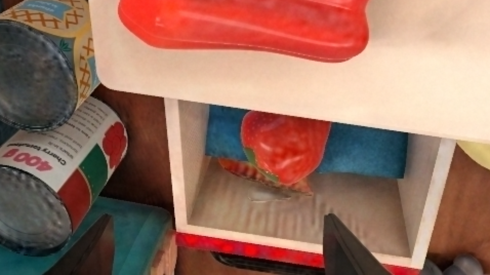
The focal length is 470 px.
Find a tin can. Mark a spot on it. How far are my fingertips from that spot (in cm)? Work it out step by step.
Where the fingertips would meet: at (218, 234), depth ≈ 12.9 cm
Tin can: at (27, 61), depth ≈ 24.0 cm
Forward = object depth - fingertip depth = 24.0 - 12.9 = 11.1 cm
Right of the fingertips ≈ -9.9 cm
Down from the fingertips ≈ -5.4 cm
Straight-line distance = sqrt(forward^2 + right^2 + down^2) = sqrt(11.1^2 + (-9.9)^2 + (-5.4)^2) = 15.8 cm
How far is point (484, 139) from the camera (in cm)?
15.4
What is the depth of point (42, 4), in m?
0.252
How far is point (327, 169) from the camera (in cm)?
23.6
